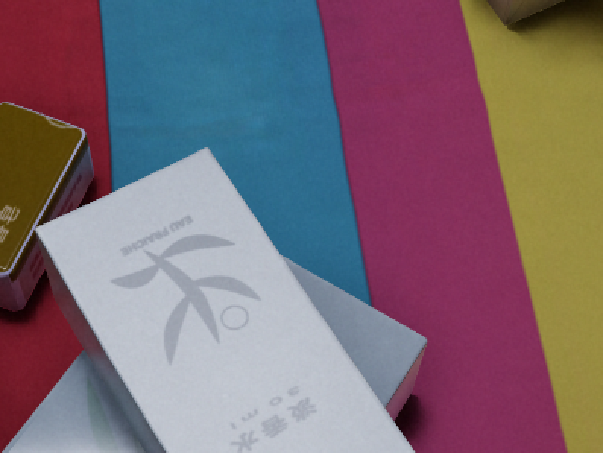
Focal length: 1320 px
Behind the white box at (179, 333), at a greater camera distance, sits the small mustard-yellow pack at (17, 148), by seven centimetres.
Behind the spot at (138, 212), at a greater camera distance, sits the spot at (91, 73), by ten centimetres.
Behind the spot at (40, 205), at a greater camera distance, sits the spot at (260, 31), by six centimetres.
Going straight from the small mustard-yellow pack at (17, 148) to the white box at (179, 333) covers ten centimetres.
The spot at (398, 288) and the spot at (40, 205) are nine centimetres apart.
